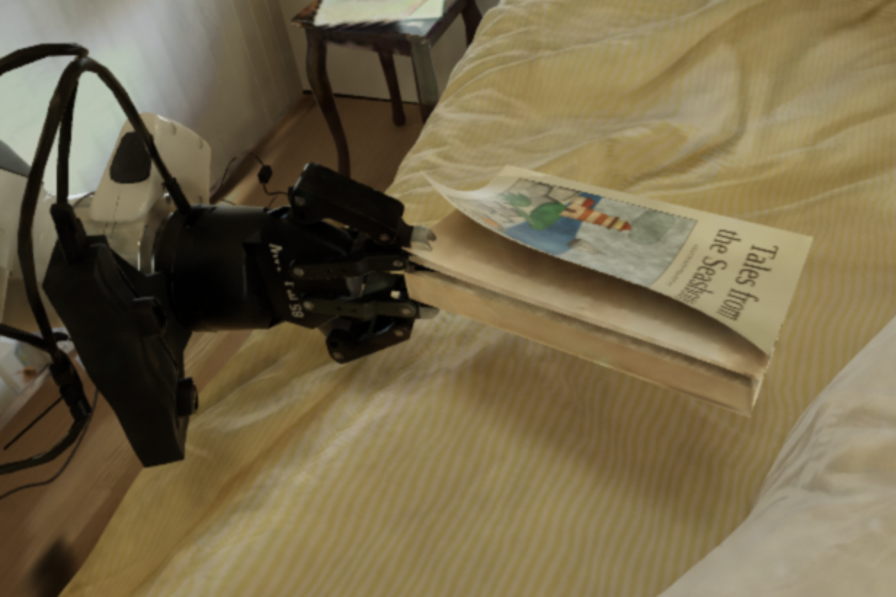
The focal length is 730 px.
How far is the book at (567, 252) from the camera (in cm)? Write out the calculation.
Physical size ~ 19.9 cm
Endpoints: (452, 212), (780, 327)
Size in pixels = sqrt((780 - 452)**2 + (327 - 212)**2) = 348 px
Distance from the camera = focal length * physical size / size in pixels = 730 * 19.9 / 348 = 41.7 cm
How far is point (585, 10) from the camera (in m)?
1.036
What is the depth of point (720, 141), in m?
0.856
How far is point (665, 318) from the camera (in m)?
0.365
